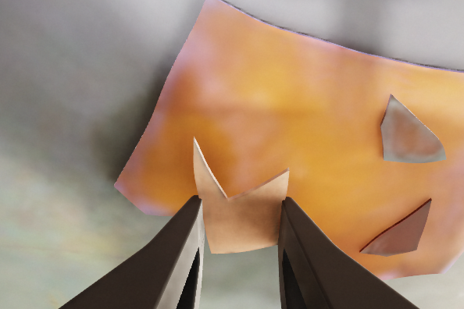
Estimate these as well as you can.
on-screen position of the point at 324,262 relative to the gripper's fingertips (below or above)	below
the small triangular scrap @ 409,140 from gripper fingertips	5 cm
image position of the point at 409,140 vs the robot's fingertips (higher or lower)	higher
